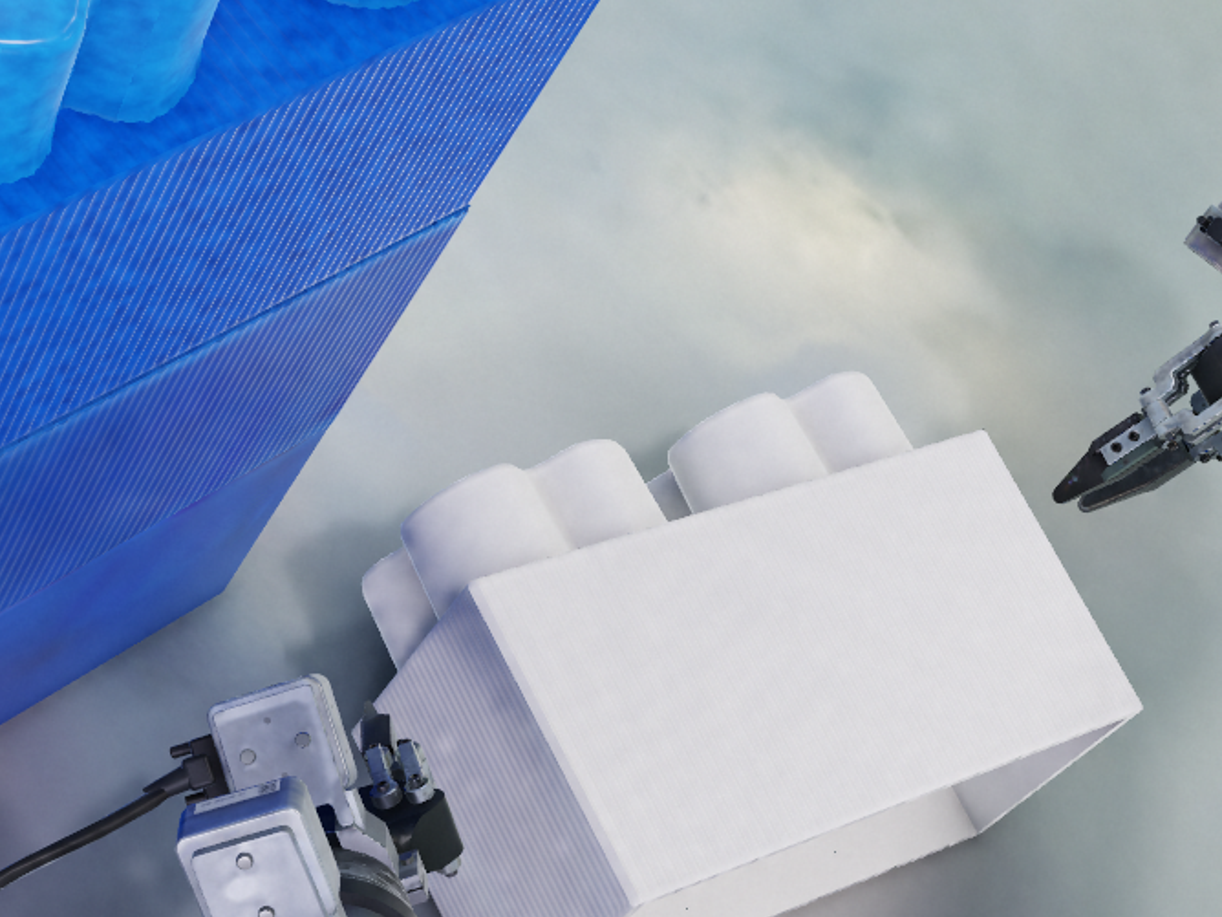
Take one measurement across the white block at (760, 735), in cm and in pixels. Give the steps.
Real span ≈ 21.5 cm
Opposite edges: (656, 478), (825, 896)
Apparent span = √((825 - 656)² + (896 - 478)²) = 451 px
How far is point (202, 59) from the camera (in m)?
0.802
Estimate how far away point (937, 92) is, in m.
1.624
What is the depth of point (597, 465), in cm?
122.4
